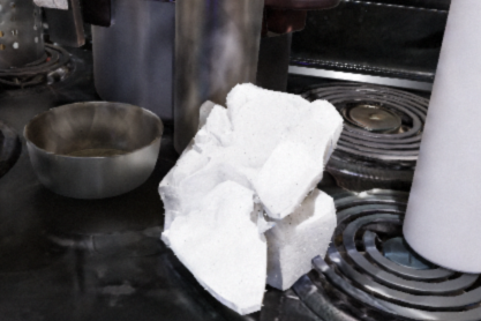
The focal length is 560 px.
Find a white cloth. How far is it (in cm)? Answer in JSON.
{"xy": [246, 204], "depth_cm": 35.4}
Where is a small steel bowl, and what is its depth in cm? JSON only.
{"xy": [91, 142], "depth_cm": 51.6}
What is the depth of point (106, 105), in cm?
51.1
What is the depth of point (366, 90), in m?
0.67
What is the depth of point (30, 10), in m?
0.65
